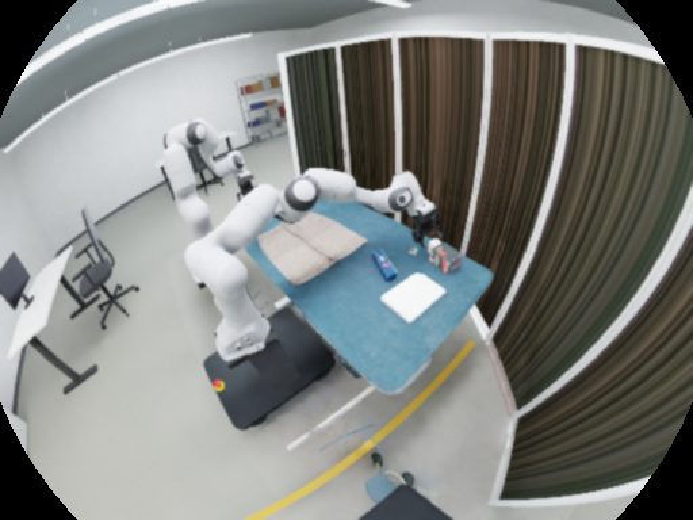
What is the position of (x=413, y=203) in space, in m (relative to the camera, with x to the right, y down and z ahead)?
(0.265, -0.222, 0.981)

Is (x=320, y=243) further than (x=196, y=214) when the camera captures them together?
Yes

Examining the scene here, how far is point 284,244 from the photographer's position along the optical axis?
1.301m

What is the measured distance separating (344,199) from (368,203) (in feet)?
0.619

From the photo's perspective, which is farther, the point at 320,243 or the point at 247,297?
the point at 320,243

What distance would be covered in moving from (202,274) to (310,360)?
969 mm

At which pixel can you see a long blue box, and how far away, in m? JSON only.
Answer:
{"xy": [391, 271], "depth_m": 1.032}

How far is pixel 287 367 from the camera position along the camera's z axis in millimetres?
1024

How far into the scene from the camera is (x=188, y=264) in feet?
2.139

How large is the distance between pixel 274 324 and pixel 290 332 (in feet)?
0.452

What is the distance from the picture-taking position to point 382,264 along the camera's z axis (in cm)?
106.8

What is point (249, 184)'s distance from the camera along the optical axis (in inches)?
53.01

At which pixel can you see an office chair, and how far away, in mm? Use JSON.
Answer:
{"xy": [417, 507], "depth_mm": 543}

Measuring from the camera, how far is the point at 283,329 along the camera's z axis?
1573mm

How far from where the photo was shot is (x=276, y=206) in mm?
755

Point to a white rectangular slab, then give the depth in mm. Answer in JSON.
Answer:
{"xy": [404, 298], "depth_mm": 960}

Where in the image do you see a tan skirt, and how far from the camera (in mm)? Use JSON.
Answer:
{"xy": [280, 244], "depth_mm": 1304}

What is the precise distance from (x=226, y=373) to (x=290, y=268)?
0.822 metres

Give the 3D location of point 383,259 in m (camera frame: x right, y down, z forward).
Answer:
(0.159, -0.003, 1.093)

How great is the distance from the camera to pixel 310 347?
146.3cm
